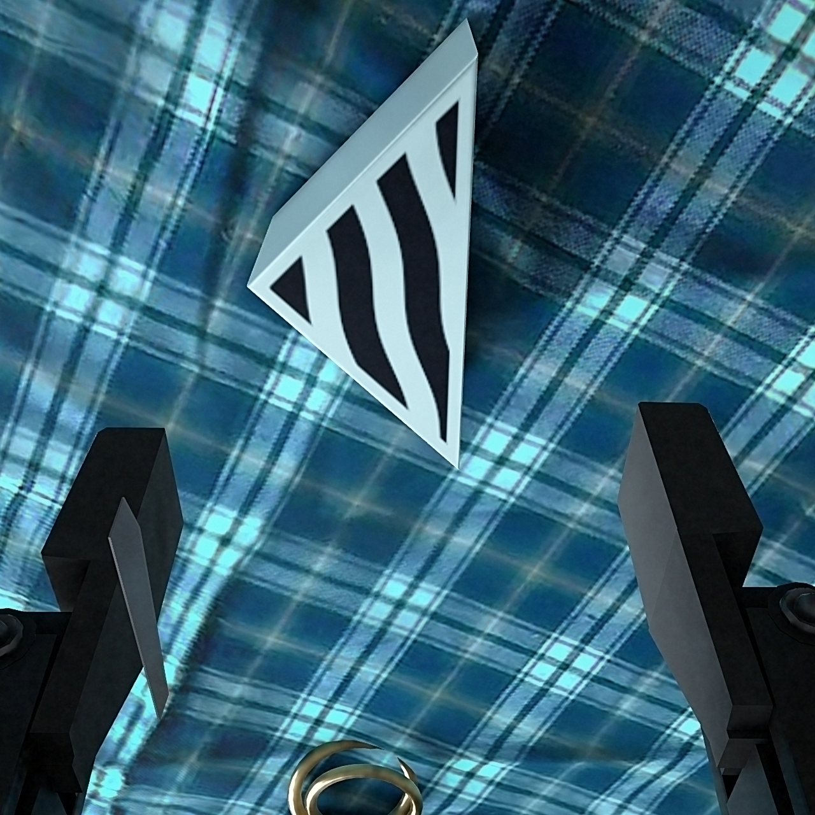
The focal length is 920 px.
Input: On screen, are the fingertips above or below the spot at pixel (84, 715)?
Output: above
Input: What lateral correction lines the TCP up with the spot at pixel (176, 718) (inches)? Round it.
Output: left: 2 inches
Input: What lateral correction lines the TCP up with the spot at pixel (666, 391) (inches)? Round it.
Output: right: 2 inches
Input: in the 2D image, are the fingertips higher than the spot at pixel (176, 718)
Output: yes
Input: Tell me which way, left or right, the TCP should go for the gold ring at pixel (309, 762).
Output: left
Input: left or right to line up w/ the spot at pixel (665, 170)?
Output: right
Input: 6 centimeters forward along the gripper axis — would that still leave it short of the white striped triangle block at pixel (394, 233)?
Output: no
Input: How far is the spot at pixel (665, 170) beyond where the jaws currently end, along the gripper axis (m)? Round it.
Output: about 0.05 meters
